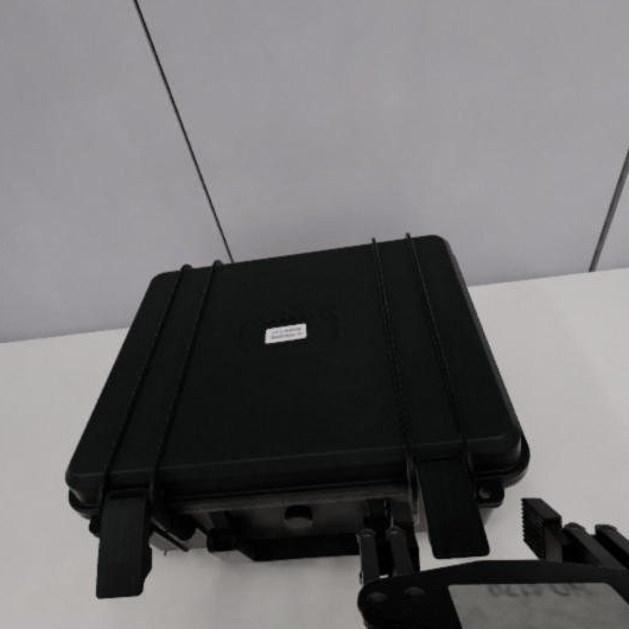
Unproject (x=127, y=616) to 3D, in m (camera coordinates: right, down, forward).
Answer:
(-0.134, 0.217, 0.309)

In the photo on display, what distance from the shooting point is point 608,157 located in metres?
0.405

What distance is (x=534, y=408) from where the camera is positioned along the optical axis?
1.220 feet

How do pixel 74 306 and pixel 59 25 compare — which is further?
pixel 74 306

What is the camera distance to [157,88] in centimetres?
37.8

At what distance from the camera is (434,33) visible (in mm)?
344

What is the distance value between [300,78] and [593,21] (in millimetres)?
231

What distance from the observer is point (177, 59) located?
36.3cm

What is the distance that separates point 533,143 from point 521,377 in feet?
0.710

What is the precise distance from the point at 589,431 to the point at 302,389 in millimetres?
252

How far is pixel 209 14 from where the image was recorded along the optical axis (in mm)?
342

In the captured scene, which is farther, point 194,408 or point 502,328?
point 502,328

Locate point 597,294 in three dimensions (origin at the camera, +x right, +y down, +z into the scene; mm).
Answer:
(303, -21, 457)

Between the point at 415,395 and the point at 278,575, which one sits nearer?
the point at 415,395

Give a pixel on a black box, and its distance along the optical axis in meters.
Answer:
(235, 449), 0.245 meters

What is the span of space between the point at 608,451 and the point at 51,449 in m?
0.503

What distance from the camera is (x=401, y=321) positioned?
0.297 m

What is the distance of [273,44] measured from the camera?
35.3 cm
